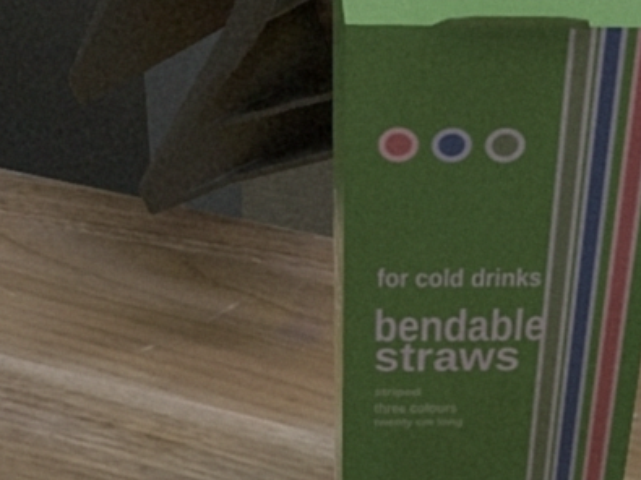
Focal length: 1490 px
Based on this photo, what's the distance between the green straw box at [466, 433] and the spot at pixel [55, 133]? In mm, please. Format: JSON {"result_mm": 581}
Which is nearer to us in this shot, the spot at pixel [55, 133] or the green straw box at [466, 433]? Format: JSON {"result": "green straw box at [466, 433]"}
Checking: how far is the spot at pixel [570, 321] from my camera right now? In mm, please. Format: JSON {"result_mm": 365}
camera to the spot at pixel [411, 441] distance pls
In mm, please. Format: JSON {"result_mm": 386}
